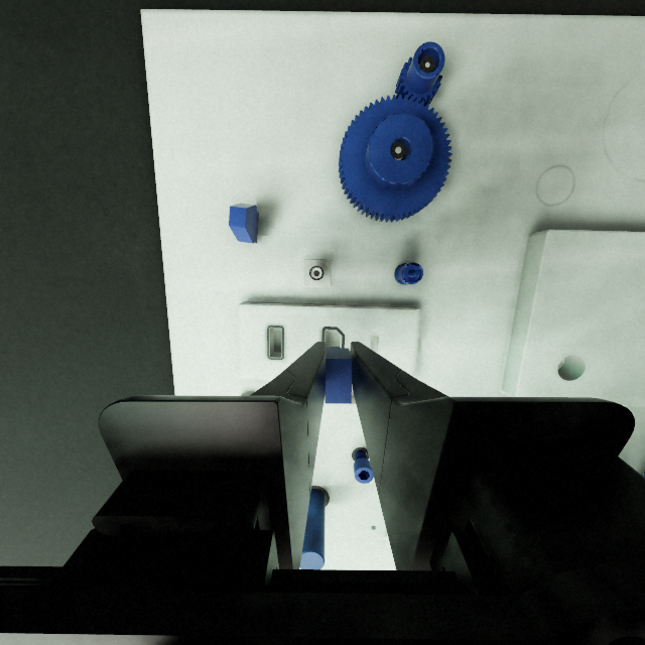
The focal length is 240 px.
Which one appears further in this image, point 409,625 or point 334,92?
point 334,92

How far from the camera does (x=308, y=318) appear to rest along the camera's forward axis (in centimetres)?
15.2

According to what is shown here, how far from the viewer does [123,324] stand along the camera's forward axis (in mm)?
171

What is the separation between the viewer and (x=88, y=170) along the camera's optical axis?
0.501 ft

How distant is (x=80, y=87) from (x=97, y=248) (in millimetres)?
94

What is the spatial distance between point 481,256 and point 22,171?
0.979 ft

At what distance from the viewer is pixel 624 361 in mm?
148

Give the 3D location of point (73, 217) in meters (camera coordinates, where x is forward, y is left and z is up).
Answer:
(0.158, 0.165, 0.070)

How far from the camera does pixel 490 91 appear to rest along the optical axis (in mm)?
135

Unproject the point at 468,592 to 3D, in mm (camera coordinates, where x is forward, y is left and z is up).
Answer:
(34, -20, -38)

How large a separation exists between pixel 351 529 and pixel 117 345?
0.221 metres

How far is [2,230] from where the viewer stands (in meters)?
0.160

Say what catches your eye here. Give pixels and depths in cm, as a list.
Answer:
- small blue block (246, 225): 12.7 cm
- small blue cylinder (413, 277): 14.2 cm
- small blue gear (424, 88): 12.3 cm

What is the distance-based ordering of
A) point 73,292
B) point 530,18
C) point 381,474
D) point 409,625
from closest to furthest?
1. point 409,625
2. point 381,474
3. point 530,18
4. point 73,292

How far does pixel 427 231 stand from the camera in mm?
149

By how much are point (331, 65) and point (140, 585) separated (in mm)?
209

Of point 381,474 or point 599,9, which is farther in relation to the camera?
point 599,9

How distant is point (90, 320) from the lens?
17.1 centimetres
